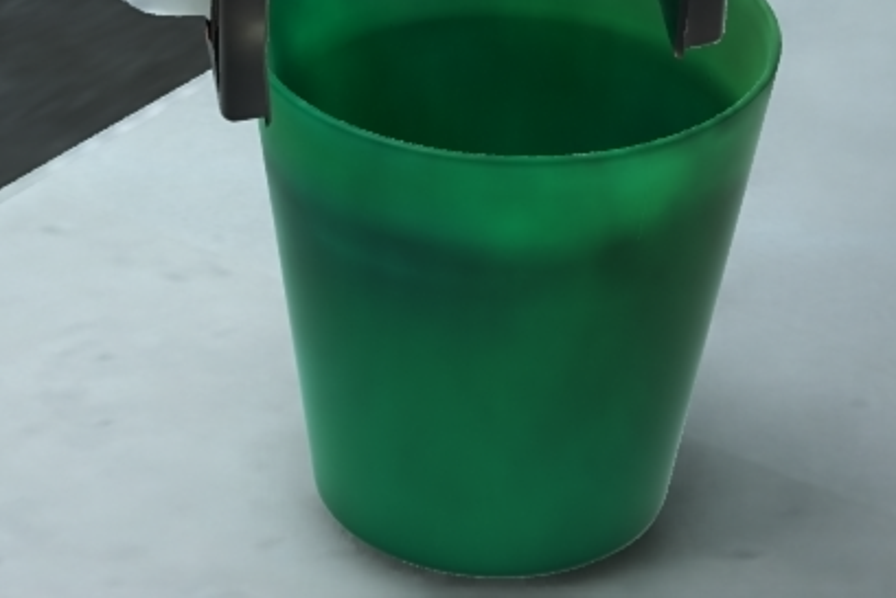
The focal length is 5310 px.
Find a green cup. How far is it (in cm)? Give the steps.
Position in the image: (546, 255)
Edges: (273, 222), (727, 263)
Apparent span = √((727 − 273)² + (263 − 222)²) = 456 px
Actual span ≈ 6.7 cm
Distance = focal length × actual span ÷ apparent span = 5310 × 6.7 ÷ 456 = 78.0 cm
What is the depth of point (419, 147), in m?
0.75
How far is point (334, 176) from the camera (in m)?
0.76
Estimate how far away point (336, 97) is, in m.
0.81
